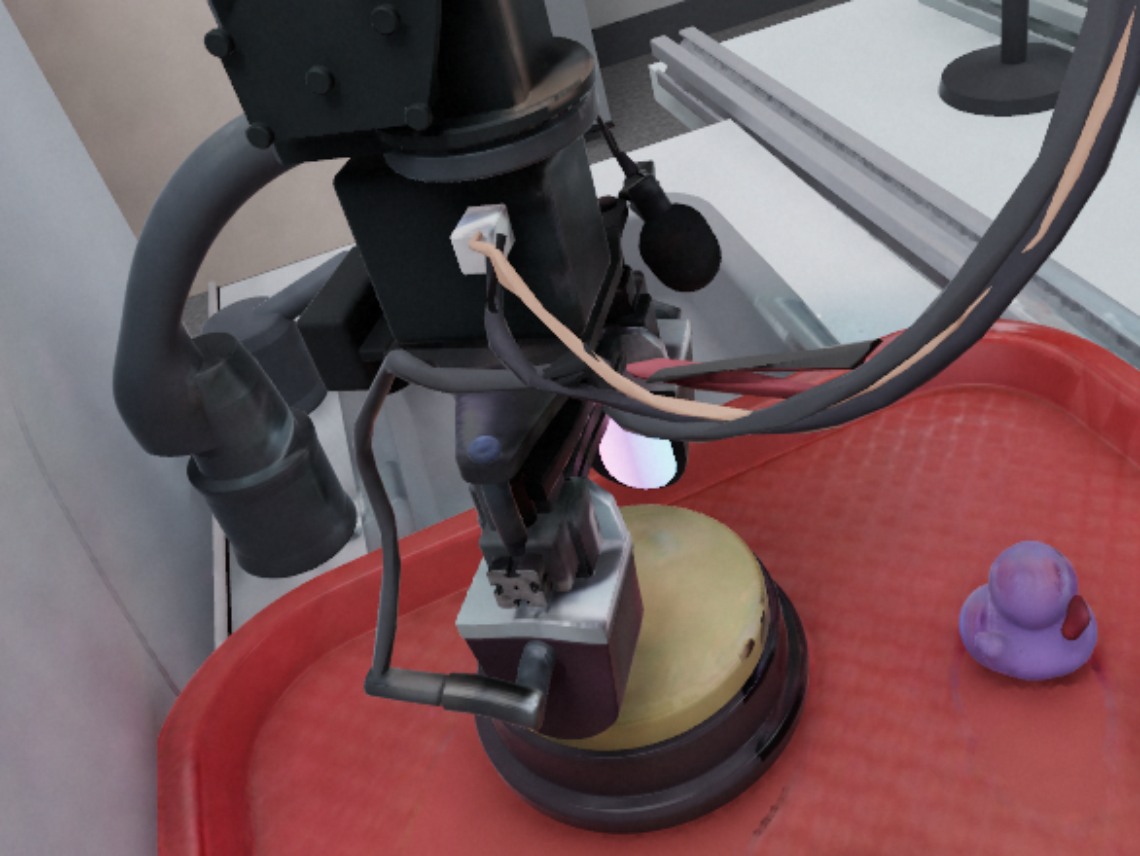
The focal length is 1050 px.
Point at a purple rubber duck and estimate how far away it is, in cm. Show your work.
Pixel: (1047, 606)
Edge pixels: (996, 671), (1073, 566)
Size in the image = √((1073 − 996)² + (671 − 566)²) = 130 px
Actual size ≈ 3.2 cm
Distance from the camera = focal length × actual size ÷ size in the image = 1050 × 3.2 ÷ 130 = 25.8 cm
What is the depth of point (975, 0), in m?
0.65
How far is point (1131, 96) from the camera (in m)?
0.12
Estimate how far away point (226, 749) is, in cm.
28.2
